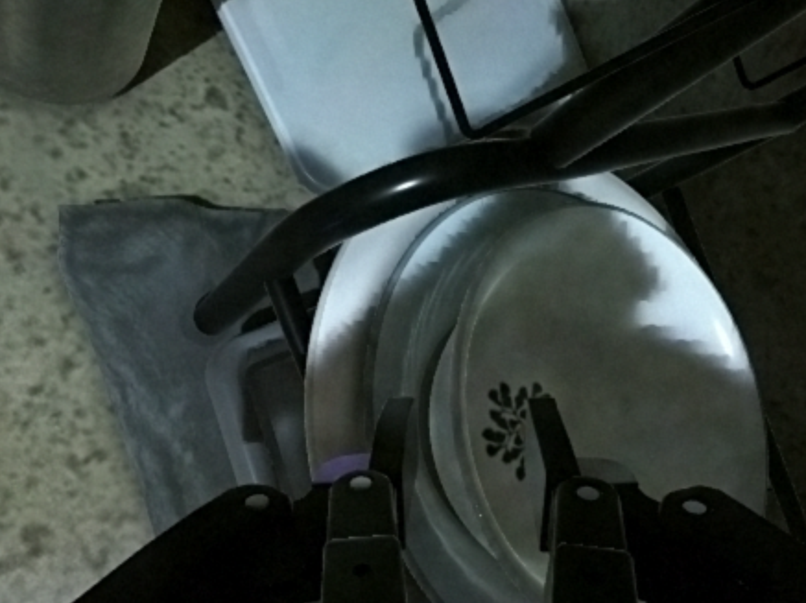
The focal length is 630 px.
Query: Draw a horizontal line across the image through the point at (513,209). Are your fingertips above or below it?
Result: Below
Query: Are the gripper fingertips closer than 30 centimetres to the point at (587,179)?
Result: Yes
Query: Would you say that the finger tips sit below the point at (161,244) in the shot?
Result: Yes
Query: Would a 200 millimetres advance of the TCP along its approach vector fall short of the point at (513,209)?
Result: No
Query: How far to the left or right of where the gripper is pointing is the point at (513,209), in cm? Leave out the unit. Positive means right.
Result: 1.7
